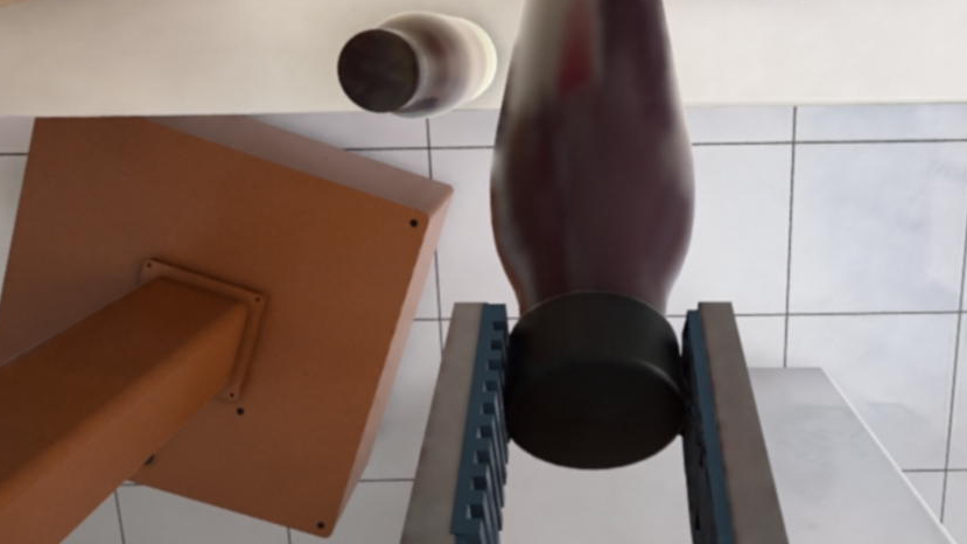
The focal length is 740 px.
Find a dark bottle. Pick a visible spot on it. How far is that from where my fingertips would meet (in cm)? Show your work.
Where the fingertips would meet: pixel (592, 348), depth ≈ 13.5 cm
Dark bottle: pixel (593, 109), depth ≈ 15.9 cm
Ahead = object depth − fingertip depth = 15.9 − 13.5 = 2.4 cm
Right of the fingertips ≈ 0.0 cm
Down from the fingertips ≈ -4.6 cm
Total distance = √(ahead² + right² + down²) = √(2.4² + 0.0² + (-4.6)²) = 5.2 cm
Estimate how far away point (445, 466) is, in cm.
10.4
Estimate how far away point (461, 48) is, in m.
0.335
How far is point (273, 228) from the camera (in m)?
1.065
